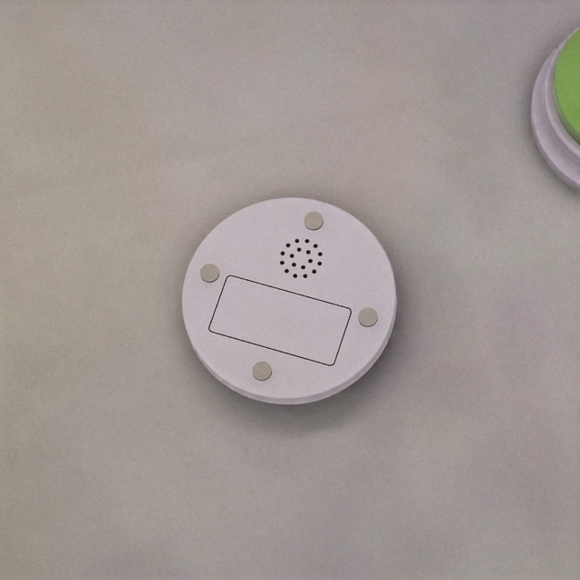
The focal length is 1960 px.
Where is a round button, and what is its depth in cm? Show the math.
Pixel: (256, 305)
Edge pixels: (182, 300), (396, 300)
Size in pixels = 396 - 182 = 214 px
Physical size ≈ 8.8 cm
Distance = focal length × physical size / size in pixels = 1960 × 8.8 / 214 = 80.6 cm
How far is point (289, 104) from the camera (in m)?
0.877
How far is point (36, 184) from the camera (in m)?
0.873
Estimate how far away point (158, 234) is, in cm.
86.0
